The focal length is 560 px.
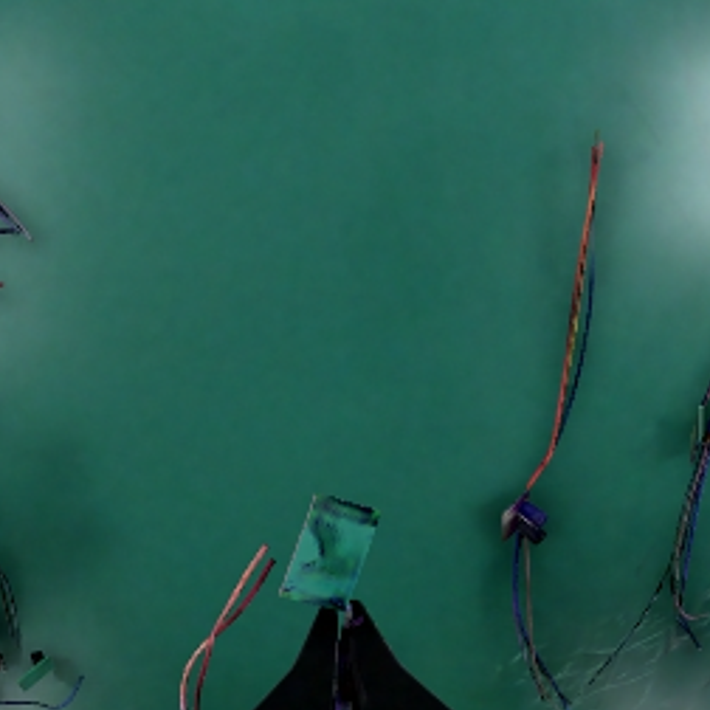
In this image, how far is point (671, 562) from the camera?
231mm

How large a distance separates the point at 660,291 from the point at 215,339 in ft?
0.585

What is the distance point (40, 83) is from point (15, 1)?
0.045 m

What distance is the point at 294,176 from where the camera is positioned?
0.635 feet

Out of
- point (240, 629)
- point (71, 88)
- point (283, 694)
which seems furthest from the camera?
point (240, 629)

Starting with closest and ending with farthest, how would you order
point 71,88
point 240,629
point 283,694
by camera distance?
point 283,694, point 71,88, point 240,629

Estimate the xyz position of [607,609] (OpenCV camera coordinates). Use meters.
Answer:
(0.119, 0.128, 0.236)

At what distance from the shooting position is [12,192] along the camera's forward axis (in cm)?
18.9

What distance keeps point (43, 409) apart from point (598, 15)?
0.282m

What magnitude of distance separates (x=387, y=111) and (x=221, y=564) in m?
0.192

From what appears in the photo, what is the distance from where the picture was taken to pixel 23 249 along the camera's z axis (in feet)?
0.636

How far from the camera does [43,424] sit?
0.207m

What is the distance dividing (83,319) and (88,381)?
0.025m

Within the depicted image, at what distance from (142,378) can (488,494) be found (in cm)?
14.2

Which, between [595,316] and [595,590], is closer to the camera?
[595,316]

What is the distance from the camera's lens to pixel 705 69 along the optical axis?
0.192 meters

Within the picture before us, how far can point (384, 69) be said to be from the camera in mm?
187

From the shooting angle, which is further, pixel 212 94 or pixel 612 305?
pixel 612 305

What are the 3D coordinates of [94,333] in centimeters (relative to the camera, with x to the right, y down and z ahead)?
(-10.0, -0.5, 20.1)

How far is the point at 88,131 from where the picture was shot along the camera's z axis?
187mm

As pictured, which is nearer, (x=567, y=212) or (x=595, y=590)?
(x=567, y=212)

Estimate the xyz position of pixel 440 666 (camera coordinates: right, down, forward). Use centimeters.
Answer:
(4.0, 14.8, 23.6)

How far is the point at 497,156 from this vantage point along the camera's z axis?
0.195m
